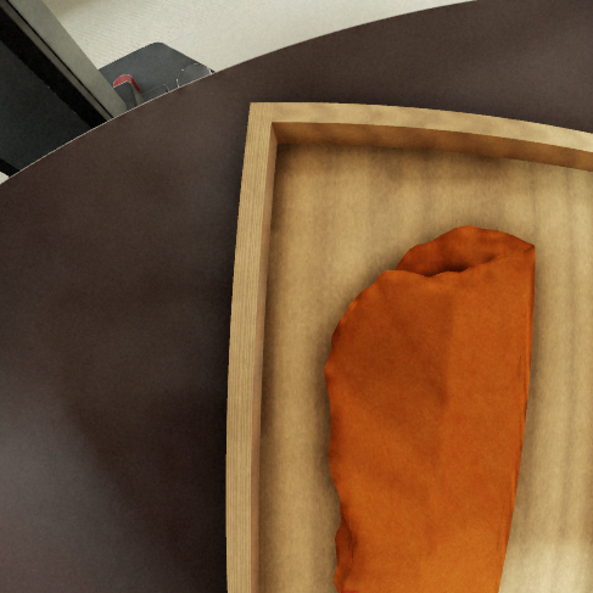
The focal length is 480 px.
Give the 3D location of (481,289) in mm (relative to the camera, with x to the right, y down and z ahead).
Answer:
(60, -3, 150)

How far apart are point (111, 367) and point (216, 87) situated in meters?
0.12

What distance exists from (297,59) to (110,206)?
0.10 metres

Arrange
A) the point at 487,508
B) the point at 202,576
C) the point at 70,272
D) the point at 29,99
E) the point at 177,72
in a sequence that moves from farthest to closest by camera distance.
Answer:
the point at 177,72
the point at 29,99
the point at 70,272
the point at 202,576
the point at 487,508

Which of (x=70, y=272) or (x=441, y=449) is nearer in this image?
(x=441, y=449)

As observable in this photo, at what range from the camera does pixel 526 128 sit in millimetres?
152

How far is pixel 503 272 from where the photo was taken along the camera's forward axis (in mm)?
152

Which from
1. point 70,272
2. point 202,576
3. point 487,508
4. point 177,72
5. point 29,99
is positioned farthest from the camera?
point 177,72

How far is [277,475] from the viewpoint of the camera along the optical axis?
0.523 ft

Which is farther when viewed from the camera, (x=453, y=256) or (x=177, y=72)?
(x=177, y=72)

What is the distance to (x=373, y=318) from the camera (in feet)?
0.50

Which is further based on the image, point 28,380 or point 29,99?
point 29,99

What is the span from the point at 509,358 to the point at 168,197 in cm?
14.0

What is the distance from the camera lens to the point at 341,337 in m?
0.16

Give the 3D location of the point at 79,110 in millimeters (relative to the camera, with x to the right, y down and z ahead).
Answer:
(-237, -205, 468)

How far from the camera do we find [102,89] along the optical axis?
519 millimetres

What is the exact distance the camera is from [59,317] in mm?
183

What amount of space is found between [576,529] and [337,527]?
0.304 ft

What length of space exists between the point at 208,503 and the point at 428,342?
100mm

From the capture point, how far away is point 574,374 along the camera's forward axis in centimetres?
15.5

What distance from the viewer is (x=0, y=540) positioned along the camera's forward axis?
173 mm

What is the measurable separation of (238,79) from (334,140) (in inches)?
2.18

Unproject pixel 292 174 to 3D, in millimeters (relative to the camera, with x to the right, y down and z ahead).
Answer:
(-2, -45, 174)
